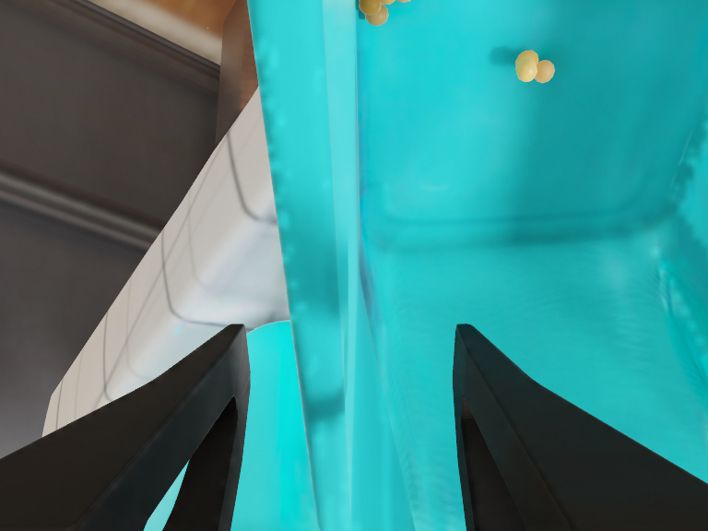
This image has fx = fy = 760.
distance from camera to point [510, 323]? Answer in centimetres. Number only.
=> 24.4
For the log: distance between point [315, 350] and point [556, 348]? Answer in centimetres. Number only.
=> 12.8
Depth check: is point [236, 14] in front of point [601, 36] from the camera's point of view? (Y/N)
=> N
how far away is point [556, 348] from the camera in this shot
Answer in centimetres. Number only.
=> 23.9
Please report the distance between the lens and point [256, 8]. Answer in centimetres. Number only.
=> 8.5
